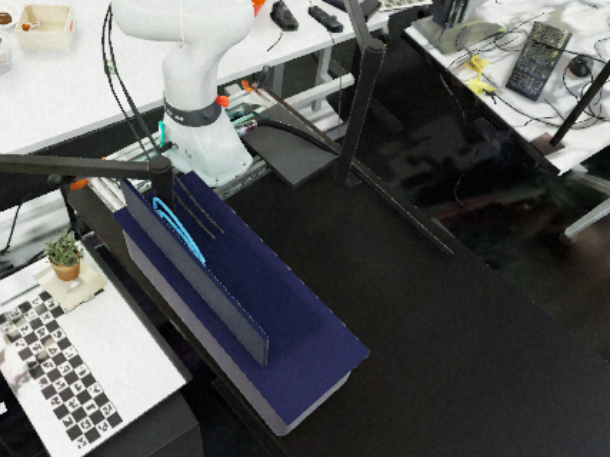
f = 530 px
Estimate the distance between the camera and the surface at (485, 187). Use m.
=> 2.47 meters.
What's the range from the camera to the black elongated block located at (283, 22) in m?
=> 1.69 meters.
Depth reading at the surface at (466, 210) in m?
=> 2.37 meters.
Find the distance between the dark blue box located at (307, 363) and the camera. Use m.
=> 0.87 meters.
